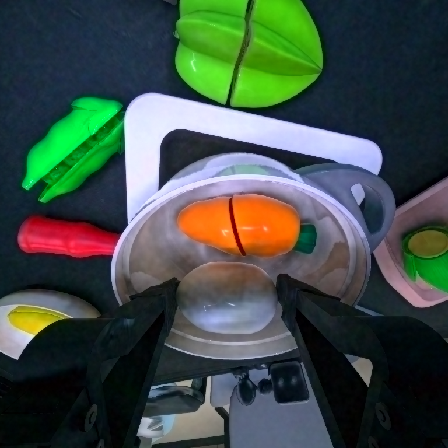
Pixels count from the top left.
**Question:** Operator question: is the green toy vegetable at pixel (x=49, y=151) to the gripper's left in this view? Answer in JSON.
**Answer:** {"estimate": true}

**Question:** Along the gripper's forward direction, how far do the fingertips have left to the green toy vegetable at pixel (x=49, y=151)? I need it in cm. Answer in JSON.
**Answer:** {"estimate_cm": 1.6}

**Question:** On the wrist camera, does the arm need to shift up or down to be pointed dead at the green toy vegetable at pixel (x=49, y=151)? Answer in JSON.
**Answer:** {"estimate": "up"}

